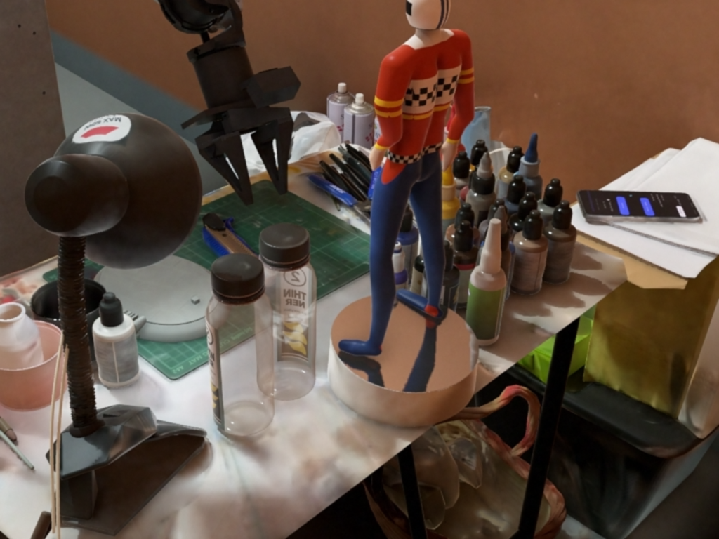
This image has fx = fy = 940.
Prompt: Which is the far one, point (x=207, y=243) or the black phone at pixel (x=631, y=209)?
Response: I think the black phone at pixel (x=631, y=209).

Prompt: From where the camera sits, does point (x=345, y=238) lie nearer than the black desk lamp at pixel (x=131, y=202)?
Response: No.

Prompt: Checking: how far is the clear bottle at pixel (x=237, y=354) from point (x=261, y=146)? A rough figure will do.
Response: The distance is about 14 inches.

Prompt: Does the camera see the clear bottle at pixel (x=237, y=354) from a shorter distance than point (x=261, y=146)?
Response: Yes.

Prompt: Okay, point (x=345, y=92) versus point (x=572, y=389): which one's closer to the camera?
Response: Point (x=572, y=389) is closest.

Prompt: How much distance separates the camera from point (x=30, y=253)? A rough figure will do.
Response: Somewhere near 49 inches.

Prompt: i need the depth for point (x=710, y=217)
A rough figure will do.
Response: Its depth is about 53 inches.

